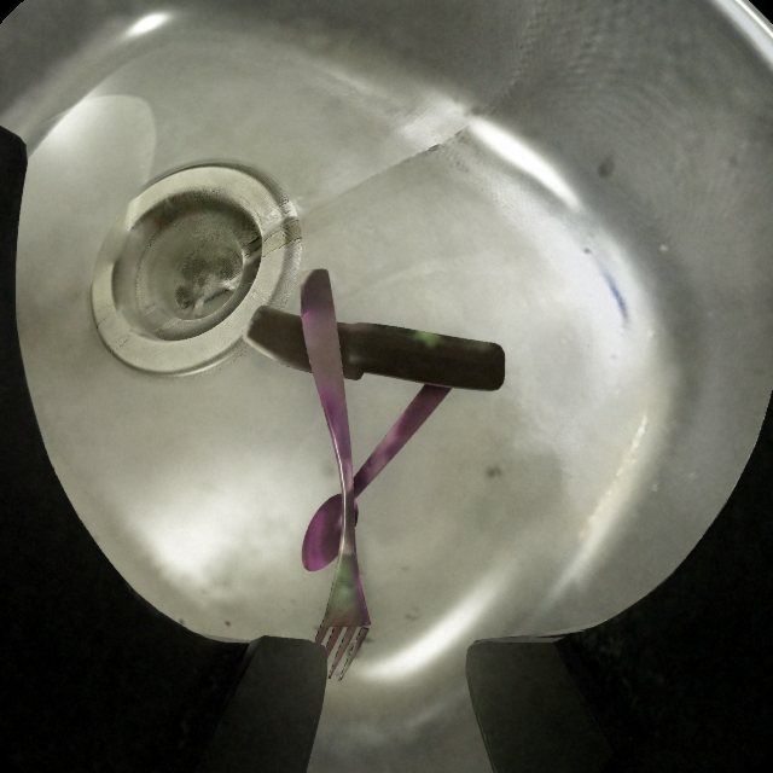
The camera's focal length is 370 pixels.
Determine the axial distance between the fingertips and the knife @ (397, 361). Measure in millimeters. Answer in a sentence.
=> The knife @ (397, 361) lies ahead of the gripper tips, along the gripper axis, by 71 millimeters.
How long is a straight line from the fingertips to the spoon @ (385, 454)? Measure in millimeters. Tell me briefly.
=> The spoon @ (385, 454) lies roughly 81 millimeters from the fingertips.
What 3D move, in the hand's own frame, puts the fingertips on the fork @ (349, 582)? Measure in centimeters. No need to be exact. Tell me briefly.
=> Go 2 centimeters left, 2 centimeters down and 6 centimeters forward.
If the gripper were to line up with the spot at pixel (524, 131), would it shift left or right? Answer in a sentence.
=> For alignment with the spot at pixel (524, 131), the direction of travel is right.
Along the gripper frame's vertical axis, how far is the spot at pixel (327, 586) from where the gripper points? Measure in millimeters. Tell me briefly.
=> Move the gripper 25 millimeters down.
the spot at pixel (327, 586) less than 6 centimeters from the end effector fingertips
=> no
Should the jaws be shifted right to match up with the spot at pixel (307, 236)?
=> no
